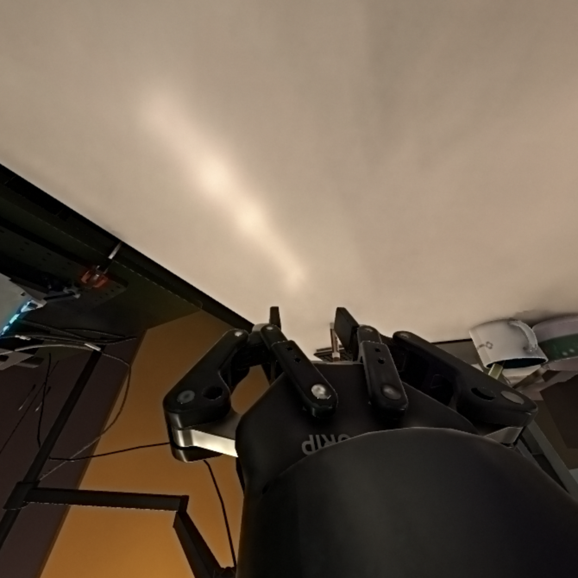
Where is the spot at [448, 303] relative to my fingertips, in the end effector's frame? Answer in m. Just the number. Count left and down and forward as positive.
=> [-0.351, 0.084, 0.238]
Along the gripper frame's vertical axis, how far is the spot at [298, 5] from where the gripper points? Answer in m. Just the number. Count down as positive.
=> -0.217
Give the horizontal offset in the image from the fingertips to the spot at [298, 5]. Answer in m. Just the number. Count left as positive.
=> 0.009
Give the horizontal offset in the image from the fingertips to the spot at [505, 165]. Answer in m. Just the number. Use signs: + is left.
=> -0.220
